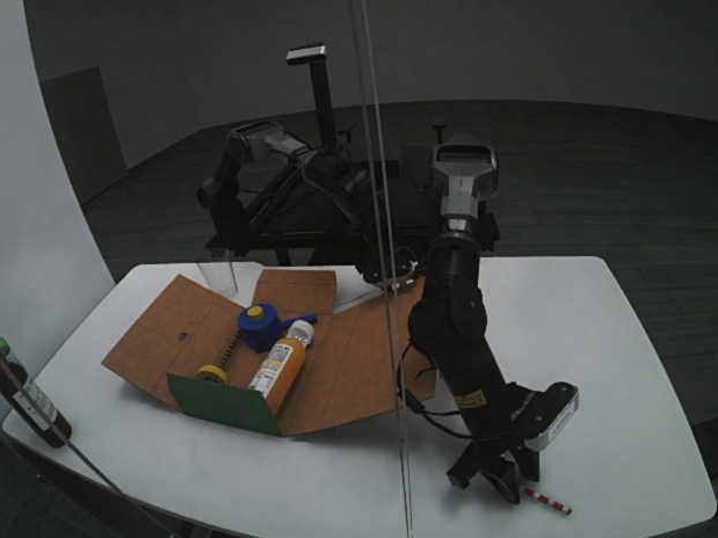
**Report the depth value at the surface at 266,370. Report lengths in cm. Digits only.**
51.7

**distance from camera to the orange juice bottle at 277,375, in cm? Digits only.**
51.4

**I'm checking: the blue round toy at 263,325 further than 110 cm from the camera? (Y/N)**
N

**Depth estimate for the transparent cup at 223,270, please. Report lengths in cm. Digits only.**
72.9

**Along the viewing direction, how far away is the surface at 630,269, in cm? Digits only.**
184.1

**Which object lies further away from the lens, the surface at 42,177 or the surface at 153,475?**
surface at 42,177

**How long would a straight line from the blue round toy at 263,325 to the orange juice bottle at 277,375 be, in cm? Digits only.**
12.6

